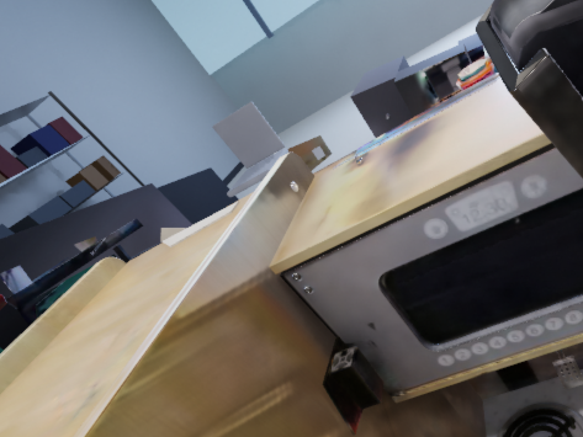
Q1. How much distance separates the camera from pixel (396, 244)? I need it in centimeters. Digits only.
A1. 30.7

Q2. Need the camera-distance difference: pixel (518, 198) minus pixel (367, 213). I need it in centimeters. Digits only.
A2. -4.5

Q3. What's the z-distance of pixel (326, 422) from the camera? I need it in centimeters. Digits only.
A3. 31.0

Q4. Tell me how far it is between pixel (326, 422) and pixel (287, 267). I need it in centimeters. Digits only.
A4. 11.7

